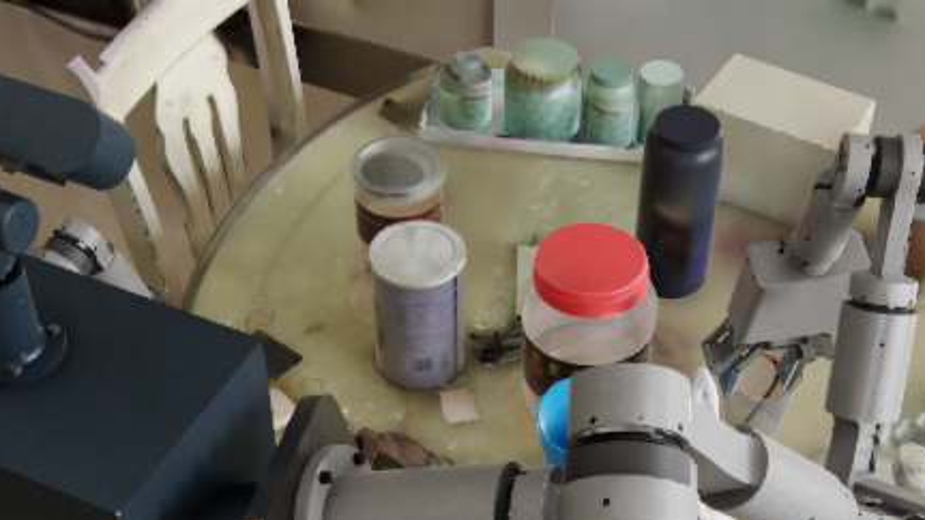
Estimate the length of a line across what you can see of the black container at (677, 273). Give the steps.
Physical size ≈ 23.4 cm
Opposite edges: (663, 298), (690, 105)
Apparent size = √((690 − 663)² + (298 − 105)²) = 195 px
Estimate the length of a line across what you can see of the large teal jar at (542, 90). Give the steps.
Physical size ≈ 13.0 cm
Opposite edges: (540, 139), (546, 38)
Apparent size = √((546 − 540)² + (139 − 38)²) = 101 px
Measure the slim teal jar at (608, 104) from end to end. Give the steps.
Physical size ≈ 11.4 cm
Opposite edges: (605, 146), (613, 56)
Apparent size = √((613 − 605)² + (146 − 56)²) = 90 px
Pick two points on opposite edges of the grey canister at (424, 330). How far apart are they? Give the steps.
Physical size ≈ 9.6 cm
Opposite edges: (375, 332), (463, 330)
Apparent size = √((463 − 375)² + (332 − 330)²) = 88 px
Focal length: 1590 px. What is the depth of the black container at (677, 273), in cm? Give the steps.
Distance = focal length × physical size ÷ apparent size = 1590 × 23.4 ÷ 195 = 190.8 cm
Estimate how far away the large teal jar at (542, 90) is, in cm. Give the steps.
Distance = focal length × physical size ÷ apparent size = 1590 × 13.0 ÷ 101 = 204.7 cm
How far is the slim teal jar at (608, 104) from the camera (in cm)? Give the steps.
Distance = focal length × physical size ÷ apparent size = 1590 × 11.4 ÷ 90 = 201.4 cm
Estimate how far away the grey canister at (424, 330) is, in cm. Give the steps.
Distance = focal length × physical size ÷ apparent size = 1590 × 9.6 ÷ 88 = 173.5 cm
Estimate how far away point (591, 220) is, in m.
1.99
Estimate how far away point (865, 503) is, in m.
1.23
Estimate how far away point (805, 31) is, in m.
2.87
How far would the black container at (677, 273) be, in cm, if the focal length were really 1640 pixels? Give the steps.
Distance = focal length × physical size ÷ apparent size = 1640 × 23.4 ÷ 195 = 196.8 cm
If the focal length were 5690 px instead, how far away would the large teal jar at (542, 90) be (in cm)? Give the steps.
Distance = focal length × physical size ÷ apparent size = 5690 × 13.0 ÷ 101 = 732.4 cm
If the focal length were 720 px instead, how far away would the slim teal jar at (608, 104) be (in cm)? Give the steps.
Distance = focal length × physical size ÷ apparent size = 720 × 11.4 ÷ 90 = 91.2 cm
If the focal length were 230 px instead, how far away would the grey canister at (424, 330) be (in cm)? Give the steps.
Distance = focal length × physical size ÷ apparent size = 230 × 9.6 ÷ 88 = 25.1 cm
